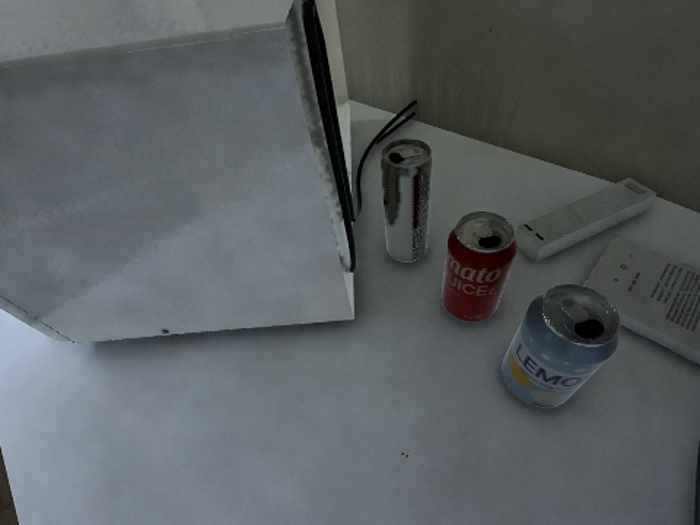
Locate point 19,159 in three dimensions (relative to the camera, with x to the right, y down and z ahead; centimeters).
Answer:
(-22.2, -6.9, 23.7)

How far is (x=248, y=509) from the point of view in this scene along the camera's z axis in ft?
1.001

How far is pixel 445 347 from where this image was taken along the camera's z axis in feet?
1.240

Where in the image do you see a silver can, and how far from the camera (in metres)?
(404, 197), 0.377 metres

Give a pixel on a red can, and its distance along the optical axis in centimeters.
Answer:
[476, 250], 30.7 centimeters

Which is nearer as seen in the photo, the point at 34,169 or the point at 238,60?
the point at 238,60

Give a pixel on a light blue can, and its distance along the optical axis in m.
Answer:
(554, 337), 0.249 m

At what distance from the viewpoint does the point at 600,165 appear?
1.714 feet

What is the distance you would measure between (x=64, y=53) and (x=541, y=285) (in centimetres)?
47.7

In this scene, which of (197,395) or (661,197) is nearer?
(197,395)

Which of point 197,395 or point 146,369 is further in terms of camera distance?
point 146,369

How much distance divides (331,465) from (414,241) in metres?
0.265

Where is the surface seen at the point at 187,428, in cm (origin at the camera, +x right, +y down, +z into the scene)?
(-16.9, 17.3, 36.0)

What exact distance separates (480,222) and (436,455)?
226mm

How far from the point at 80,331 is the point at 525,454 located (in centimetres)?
49.7

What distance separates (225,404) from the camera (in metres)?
0.371

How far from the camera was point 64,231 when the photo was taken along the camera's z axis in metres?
0.288

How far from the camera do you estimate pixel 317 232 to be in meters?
0.290

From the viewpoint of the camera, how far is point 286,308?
1.241ft

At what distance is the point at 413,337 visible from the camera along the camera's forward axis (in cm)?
39.2
